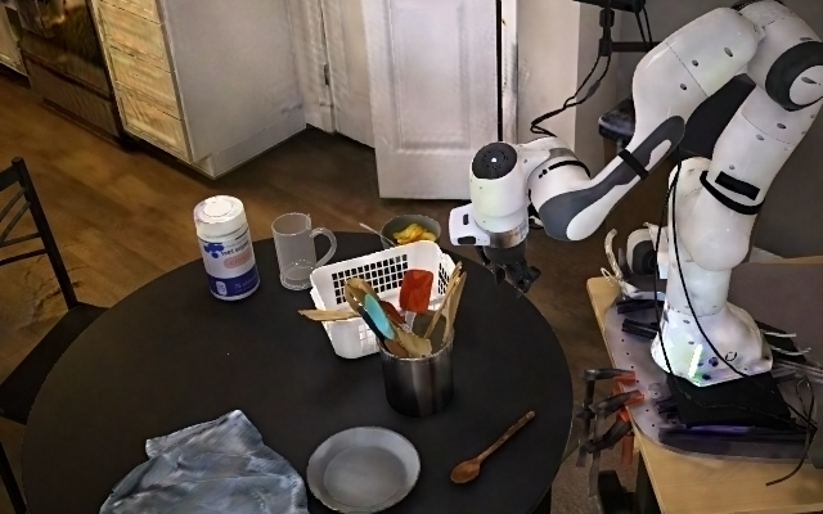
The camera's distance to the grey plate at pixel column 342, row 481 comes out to 1.78 m.
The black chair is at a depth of 2.47 m.
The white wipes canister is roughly 0.11 m across.
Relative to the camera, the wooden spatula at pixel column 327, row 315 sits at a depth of 1.95 m.
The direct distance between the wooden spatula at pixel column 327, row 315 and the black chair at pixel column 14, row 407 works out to 1.00 m.
